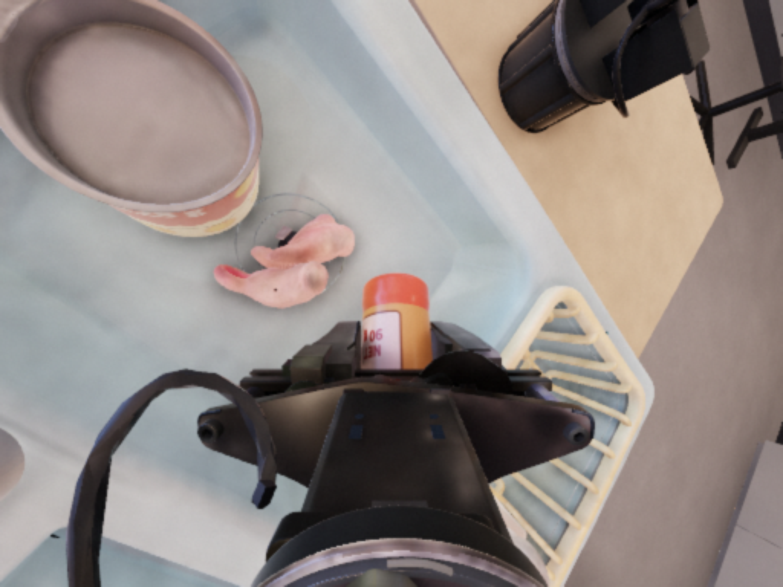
**To point directly at the pink toy at (302, 259), which way does the arm need to shift in the wrist camera view, upward or downward?
[A] up [B] down**
[A]

**how much to nudge the hand left or right for the pink toy at (302, 259)
[A] left: 0.048 metres [B] right: 0.048 metres**
[A]

**For the next grasp on the yellow dish rack at (520, 340), shift left or shift right?
[A] left [B] right**
[B]

**how far forward along the approach axis is the pink toy at (302, 259) relative to the finger tips
Report lengths in meters.**
0.012 metres.

**In the approach direction, what's the distance between the fingertips and the yellow dish rack at (520, 340), in meters?**
0.009 metres.

